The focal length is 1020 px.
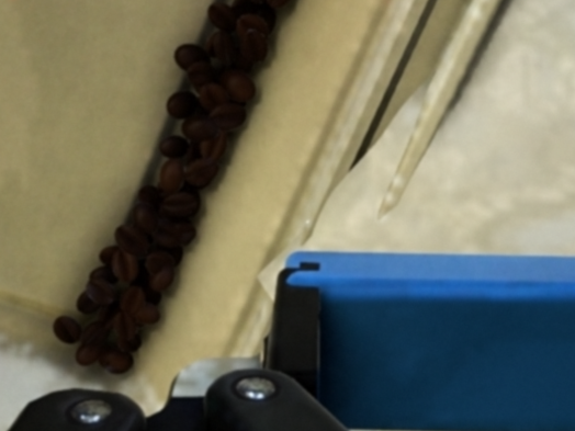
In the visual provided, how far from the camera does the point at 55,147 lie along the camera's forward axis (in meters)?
0.304

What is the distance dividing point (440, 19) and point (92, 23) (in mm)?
98

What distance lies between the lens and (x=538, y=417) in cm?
15.2

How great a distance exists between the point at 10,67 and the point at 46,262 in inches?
2.32

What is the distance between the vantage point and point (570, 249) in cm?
26.9

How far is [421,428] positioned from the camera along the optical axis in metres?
0.153

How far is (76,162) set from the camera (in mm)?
307

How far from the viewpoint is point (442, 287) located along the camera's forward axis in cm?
15.0

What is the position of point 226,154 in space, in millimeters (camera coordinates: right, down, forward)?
(-19, -18, 314)

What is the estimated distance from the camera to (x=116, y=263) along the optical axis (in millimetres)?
309

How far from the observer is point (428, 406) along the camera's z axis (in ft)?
0.499

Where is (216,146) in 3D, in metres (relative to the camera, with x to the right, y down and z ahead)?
(-0.021, -0.020, 0.307)

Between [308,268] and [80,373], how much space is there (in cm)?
18.6
